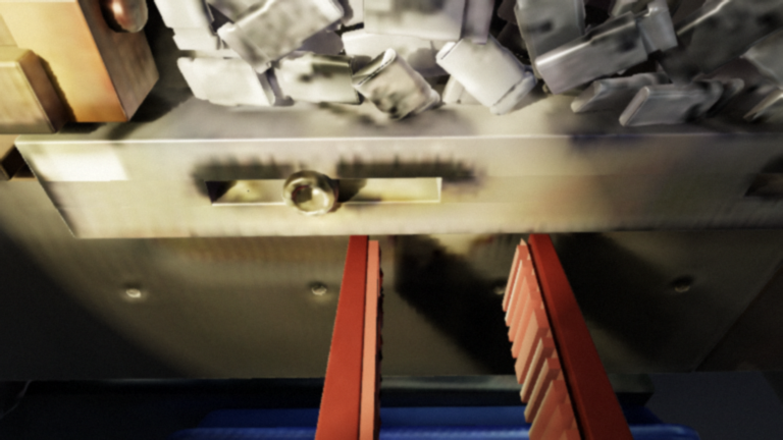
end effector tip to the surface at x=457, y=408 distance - 233 mm
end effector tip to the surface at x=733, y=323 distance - 102 mm
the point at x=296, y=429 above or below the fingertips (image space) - below
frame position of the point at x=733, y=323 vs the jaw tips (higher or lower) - lower
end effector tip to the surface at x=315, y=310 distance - 48 mm
